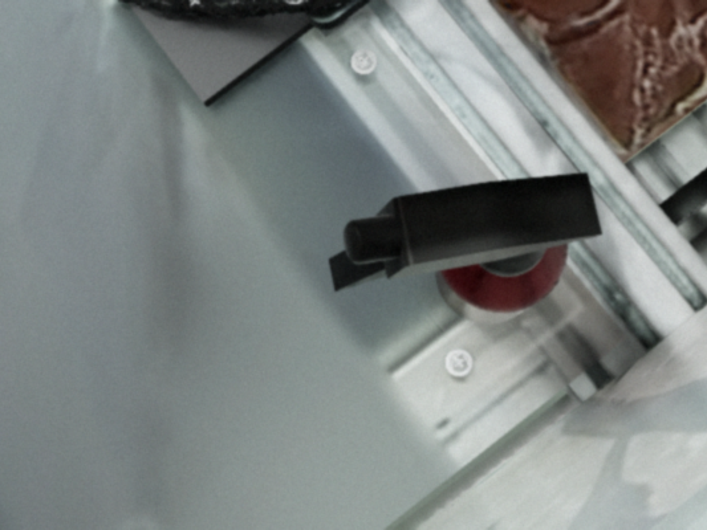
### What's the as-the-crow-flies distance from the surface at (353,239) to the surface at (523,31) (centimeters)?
24.6cm

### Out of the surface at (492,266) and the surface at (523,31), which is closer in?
The surface at (492,266)

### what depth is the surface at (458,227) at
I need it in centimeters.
26.1cm

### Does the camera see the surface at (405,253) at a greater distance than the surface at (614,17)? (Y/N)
N

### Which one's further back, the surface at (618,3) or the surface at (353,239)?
The surface at (618,3)

